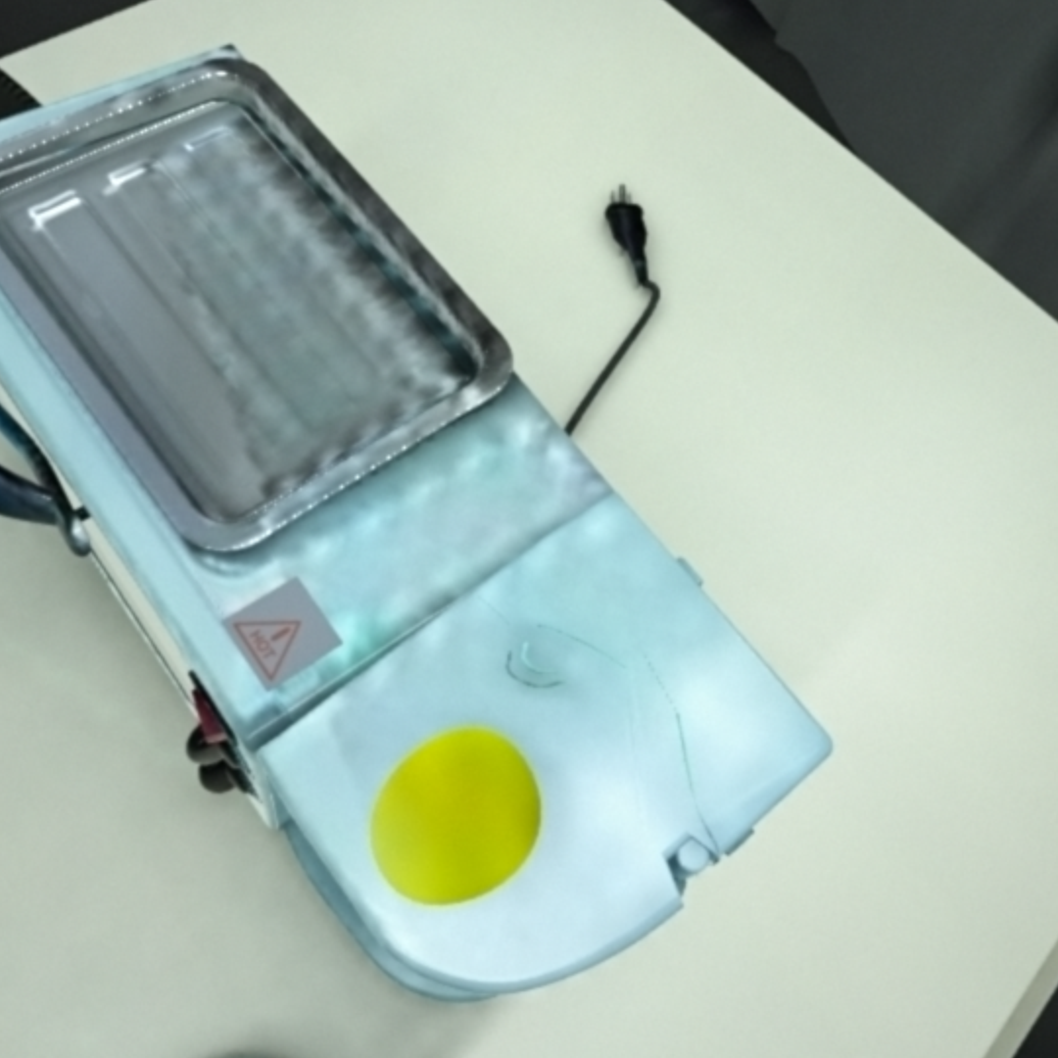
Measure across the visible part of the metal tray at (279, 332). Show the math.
Actual size ≈ 16.2 cm
Opposite edges: (72, 389), (363, 178)
Size in pixels = √((363 - 72)² + (389 - 178)²) = 359 px
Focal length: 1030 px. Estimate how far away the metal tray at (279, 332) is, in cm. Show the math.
Depth = focal length · actual size / size in pixels = 1030 · 16.2 / 359 = 46.5 cm
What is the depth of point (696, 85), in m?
0.888
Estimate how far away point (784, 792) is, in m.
0.389
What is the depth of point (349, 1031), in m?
0.508
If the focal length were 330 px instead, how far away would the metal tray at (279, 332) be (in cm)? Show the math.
Depth = focal length · actual size / size in pixels = 330 · 16.2 / 359 = 14.9 cm
